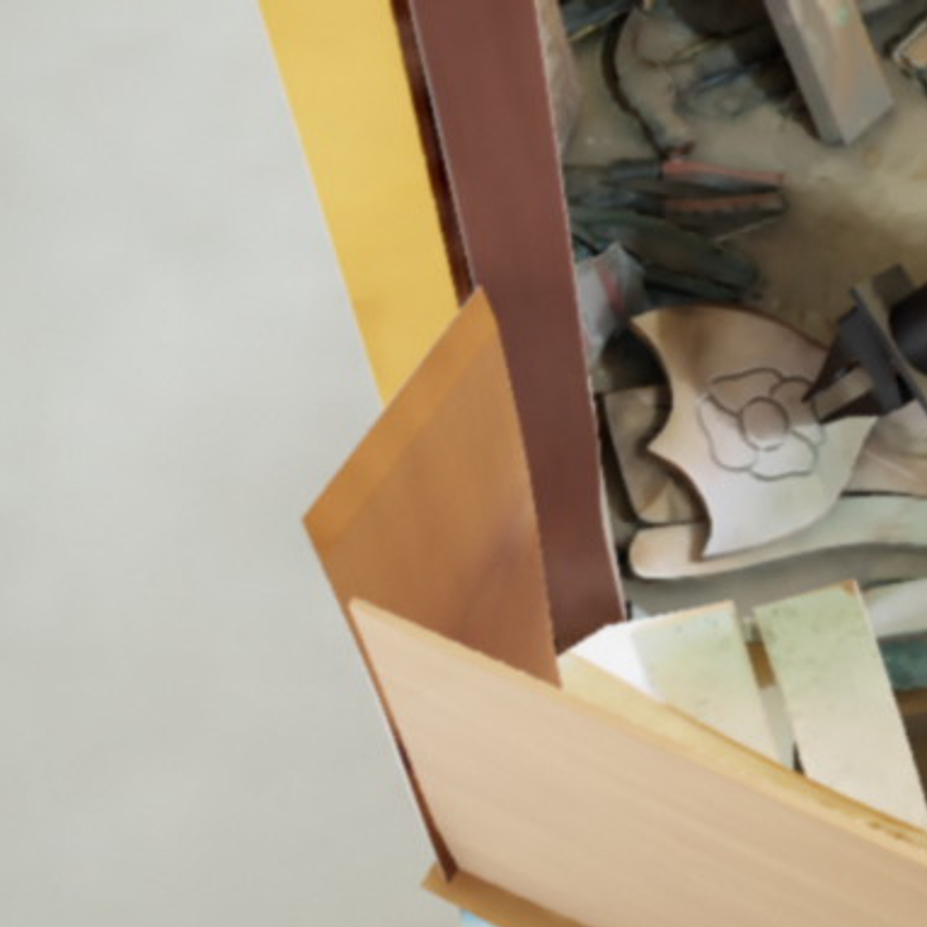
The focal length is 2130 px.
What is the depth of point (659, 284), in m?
1.647
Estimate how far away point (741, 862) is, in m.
0.950
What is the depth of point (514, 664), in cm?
115.3
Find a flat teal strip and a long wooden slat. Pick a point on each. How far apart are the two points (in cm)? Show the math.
Flat teal strip: pixel (904, 674), depth ≈ 150.7 cm
Long wooden slat: pixel (831, 39), depth ≈ 166.2 cm
Offset across the image ≈ 48.5 cm
Depth offset = 166.2 - 150.7 = 15.5 cm
Straight-line distance = sqrt(offset across the image^2 + depth offset^2) = sqrt(48.5^2 + 15.5^2) = 50.9 cm
